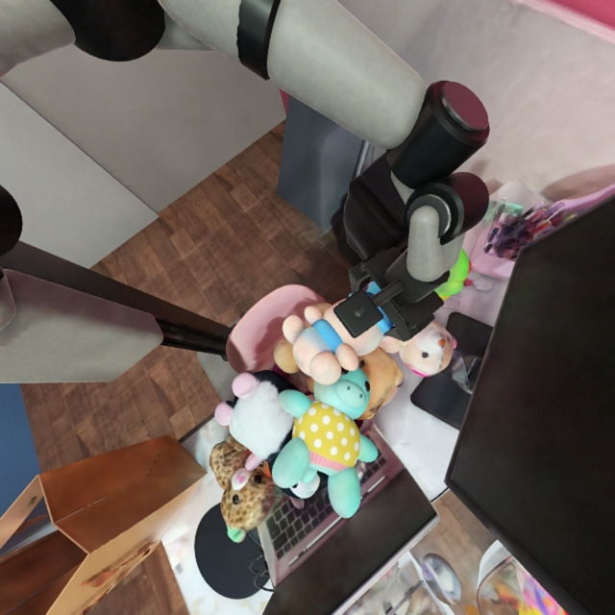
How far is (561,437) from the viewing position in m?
0.246

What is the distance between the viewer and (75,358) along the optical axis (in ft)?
1.439

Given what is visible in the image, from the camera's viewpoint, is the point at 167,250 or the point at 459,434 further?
the point at 167,250

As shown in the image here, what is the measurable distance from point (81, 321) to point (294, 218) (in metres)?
1.489

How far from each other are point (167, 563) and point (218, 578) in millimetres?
1116

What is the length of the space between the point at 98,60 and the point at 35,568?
194.0 cm

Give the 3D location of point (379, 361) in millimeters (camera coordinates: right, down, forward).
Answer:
(128, 97, 430)

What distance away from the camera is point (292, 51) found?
170mm

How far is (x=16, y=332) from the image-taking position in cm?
33.6

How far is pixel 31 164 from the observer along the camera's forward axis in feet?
4.252

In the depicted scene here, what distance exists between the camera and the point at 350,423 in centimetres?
34.8

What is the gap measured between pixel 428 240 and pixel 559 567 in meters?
0.298

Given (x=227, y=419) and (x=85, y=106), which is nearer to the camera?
(x=227, y=419)

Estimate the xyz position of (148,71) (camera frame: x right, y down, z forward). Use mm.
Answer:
(-875, -1298, 1325)

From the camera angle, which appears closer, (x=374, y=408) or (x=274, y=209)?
(x=374, y=408)

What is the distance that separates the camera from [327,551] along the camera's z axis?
400 millimetres

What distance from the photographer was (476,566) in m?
1.044

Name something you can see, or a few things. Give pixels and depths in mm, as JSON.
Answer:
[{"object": "turquoise plush toy", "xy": [319, 430], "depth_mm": 334}]
